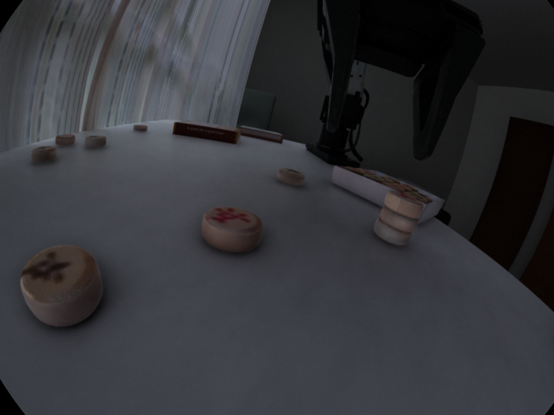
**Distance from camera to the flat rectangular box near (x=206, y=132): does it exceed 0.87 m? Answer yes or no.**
no

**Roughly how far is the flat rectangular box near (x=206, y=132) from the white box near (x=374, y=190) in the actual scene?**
about 0.290 m

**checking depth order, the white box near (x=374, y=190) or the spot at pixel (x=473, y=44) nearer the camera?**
the spot at pixel (x=473, y=44)

